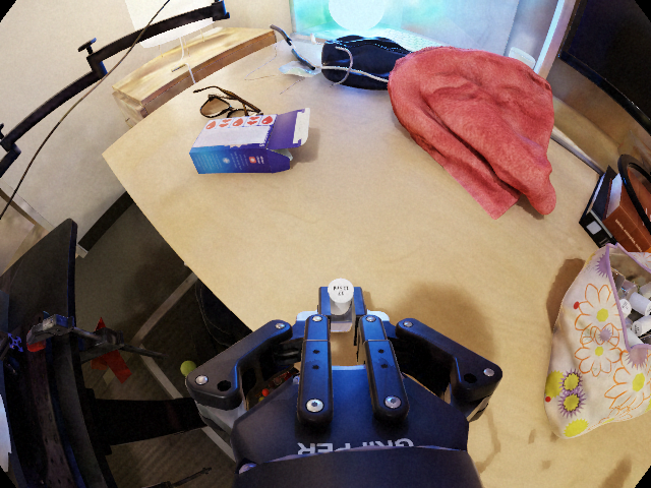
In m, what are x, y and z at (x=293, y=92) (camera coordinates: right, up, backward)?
(-0.055, 0.261, -0.414)

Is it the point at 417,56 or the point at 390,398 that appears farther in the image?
the point at 417,56

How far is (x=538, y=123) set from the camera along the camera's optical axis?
0.838ft

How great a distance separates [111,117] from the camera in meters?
0.92

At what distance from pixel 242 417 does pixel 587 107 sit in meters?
0.84

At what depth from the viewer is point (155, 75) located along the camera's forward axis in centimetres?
65.6

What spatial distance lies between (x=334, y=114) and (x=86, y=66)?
1224 mm

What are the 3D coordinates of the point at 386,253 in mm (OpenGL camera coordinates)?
(59, -9, -260)

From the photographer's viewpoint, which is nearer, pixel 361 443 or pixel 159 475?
pixel 361 443

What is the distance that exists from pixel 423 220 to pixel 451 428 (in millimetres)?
234

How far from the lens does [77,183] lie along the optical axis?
92.9cm

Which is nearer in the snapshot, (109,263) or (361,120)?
(361,120)

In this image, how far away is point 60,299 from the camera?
225 millimetres

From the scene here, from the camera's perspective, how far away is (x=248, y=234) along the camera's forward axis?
0.907 ft

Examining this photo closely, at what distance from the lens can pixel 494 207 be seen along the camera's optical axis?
0.920 ft

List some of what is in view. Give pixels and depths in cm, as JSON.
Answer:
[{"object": "sunglasses", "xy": [220, 108], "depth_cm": 40.0}, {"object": "red towel", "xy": [458, 102], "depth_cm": 27.0}, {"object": "floral bag", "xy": [586, 366], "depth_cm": 14.1}]

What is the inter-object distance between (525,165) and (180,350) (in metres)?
1.16

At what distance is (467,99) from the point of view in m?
0.27
